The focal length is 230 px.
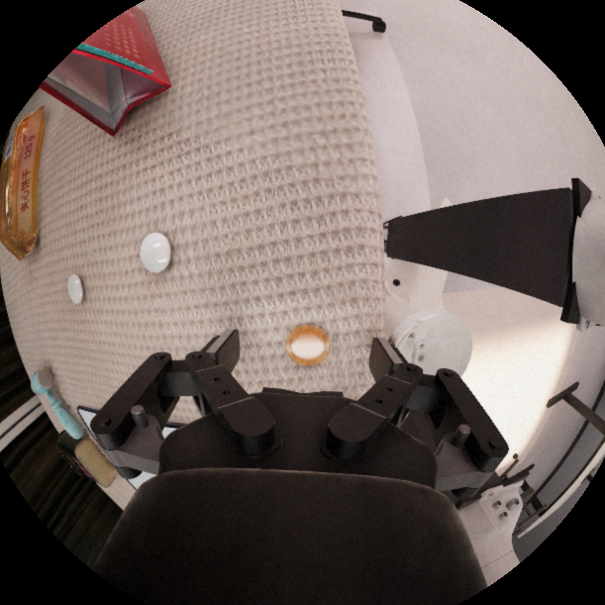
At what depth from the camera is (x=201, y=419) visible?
64 millimetres

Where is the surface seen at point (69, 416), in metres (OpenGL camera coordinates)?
(-0.356, -0.175, -0.200)

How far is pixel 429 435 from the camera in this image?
42.6 cm

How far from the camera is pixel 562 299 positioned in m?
0.147

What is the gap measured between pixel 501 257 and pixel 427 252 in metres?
0.259

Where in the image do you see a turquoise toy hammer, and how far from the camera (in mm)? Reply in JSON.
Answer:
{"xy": [72, 421], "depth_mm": 200}

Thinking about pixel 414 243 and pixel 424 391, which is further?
pixel 414 243

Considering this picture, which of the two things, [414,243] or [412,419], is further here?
[414,243]

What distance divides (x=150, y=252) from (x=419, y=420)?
0.617 meters

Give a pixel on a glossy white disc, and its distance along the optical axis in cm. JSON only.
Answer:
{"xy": [159, 252], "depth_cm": 14.0}

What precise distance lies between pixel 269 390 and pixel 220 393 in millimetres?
21

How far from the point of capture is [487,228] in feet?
0.940

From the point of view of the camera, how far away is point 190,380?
0.318ft

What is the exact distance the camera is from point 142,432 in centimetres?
5.8

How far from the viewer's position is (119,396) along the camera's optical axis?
0.063 metres

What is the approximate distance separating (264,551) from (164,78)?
248 mm

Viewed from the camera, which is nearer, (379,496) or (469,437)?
(379,496)

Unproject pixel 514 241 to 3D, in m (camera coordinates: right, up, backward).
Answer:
(0.299, 0.086, -0.227)

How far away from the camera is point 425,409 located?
94mm

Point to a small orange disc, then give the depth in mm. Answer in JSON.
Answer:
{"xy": [302, 351], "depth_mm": 156}
